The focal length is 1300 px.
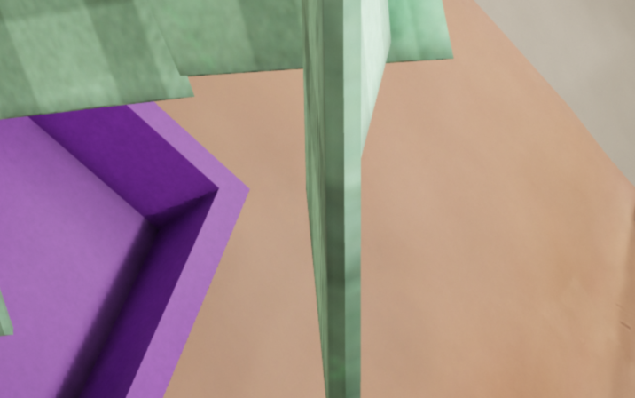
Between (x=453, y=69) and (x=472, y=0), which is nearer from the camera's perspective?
(x=453, y=69)

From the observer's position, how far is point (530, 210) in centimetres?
134.1

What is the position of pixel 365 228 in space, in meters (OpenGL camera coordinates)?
(0.041, -0.026, -1.119)

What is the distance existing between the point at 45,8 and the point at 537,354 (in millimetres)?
967

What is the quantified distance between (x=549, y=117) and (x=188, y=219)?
68.4cm

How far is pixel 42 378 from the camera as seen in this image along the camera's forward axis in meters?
0.794

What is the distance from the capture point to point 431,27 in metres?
0.278

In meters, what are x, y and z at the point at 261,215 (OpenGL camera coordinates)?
(-0.044, -0.013, -1.026)

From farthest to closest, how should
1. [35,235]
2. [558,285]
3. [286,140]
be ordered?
[558,285] > [286,140] > [35,235]

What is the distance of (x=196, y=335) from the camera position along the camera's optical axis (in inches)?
35.96

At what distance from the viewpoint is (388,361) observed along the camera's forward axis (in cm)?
105.6

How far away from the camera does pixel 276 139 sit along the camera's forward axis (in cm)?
108.7

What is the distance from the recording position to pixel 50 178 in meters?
0.876

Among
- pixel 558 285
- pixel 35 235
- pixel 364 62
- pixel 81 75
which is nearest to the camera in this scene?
pixel 364 62

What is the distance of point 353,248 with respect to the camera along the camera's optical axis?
0.156m

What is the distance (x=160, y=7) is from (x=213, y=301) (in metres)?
0.653

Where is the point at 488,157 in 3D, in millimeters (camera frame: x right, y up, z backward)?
(173, 42, -1329)

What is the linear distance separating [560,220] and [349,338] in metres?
1.242

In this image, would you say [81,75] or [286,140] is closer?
[81,75]

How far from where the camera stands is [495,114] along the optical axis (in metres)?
1.383

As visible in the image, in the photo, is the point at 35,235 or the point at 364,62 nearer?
the point at 364,62

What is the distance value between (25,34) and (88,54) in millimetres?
18

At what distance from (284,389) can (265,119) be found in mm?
248
